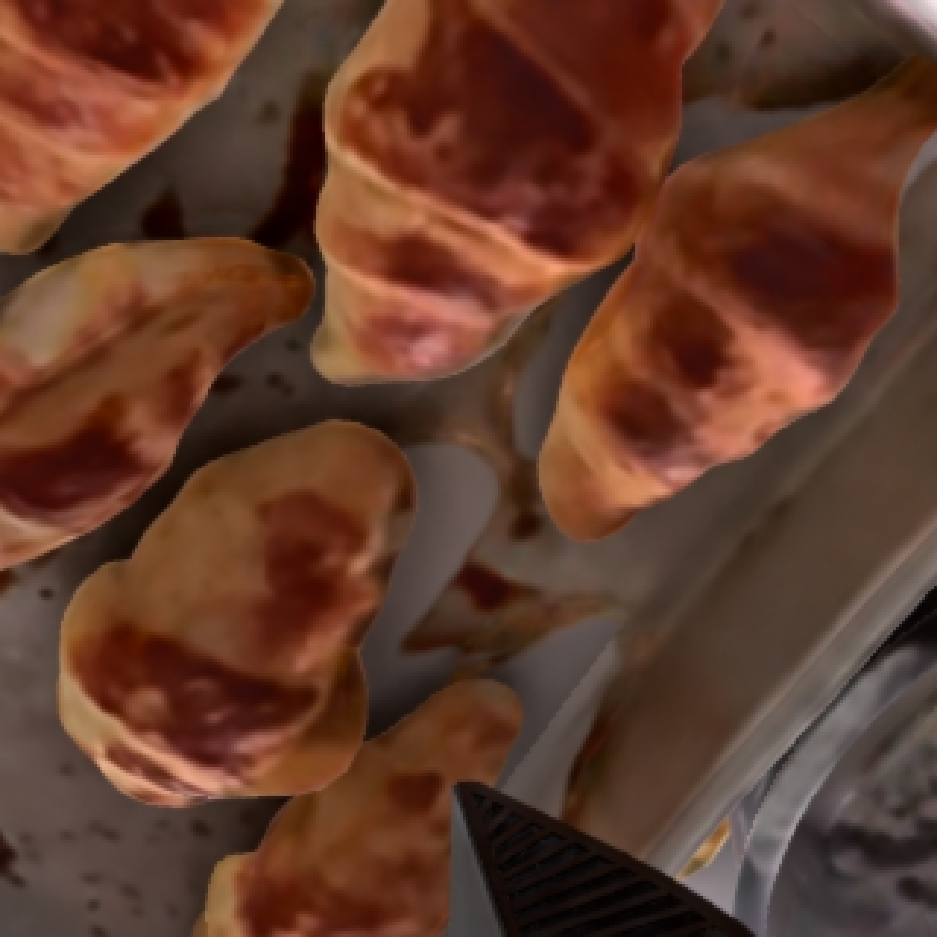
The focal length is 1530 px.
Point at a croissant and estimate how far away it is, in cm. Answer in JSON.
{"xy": [745, 335], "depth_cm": 25.4}
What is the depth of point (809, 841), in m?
0.509
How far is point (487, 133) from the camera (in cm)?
23.5
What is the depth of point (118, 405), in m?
0.257
